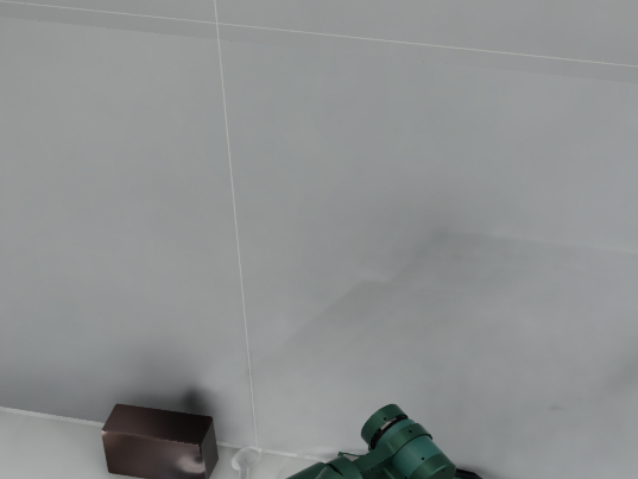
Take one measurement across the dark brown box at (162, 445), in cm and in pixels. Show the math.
Physical span ~ 15.4 cm
Edges: (102, 437), (218, 453)
Apparent span = sqrt((218 - 102)**2 + (453 - 437)**2) = 117 px
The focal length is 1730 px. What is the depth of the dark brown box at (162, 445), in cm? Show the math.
Depth = focal length * physical span / apparent span = 1730 * 15.4 / 117 = 227.7 cm
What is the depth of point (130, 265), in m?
2.189
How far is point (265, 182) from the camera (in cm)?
205.4
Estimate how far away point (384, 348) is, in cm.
216.5
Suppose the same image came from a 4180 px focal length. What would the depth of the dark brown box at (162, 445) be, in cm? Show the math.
Depth = focal length * physical span / apparent span = 4180 * 15.4 / 117 = 550.2 cm
